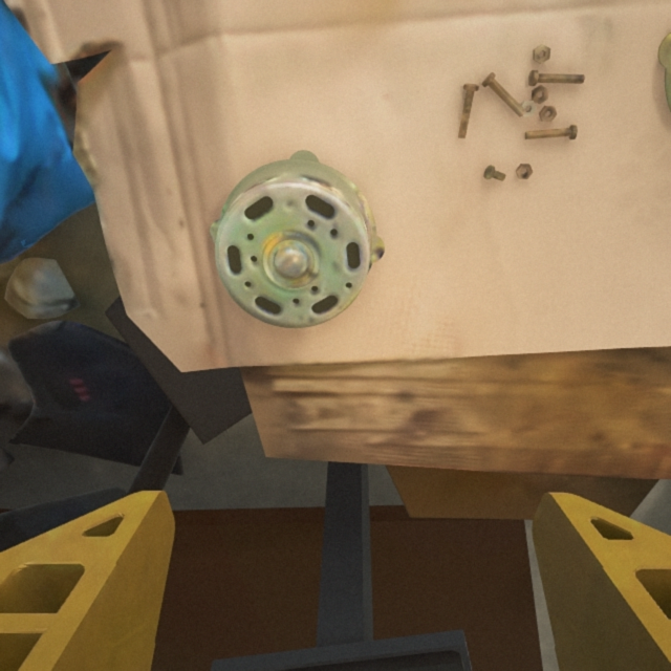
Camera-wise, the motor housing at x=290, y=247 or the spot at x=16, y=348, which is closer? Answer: The motor housing at x=290, y=247.
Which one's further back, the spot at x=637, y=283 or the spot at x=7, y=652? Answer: The spot at x=637, y=283.
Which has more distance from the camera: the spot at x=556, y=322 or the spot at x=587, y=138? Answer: The spot at x=556, y=322.
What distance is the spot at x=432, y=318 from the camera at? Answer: 31.0 centimetres.
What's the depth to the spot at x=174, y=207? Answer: 28.4 centimetres.
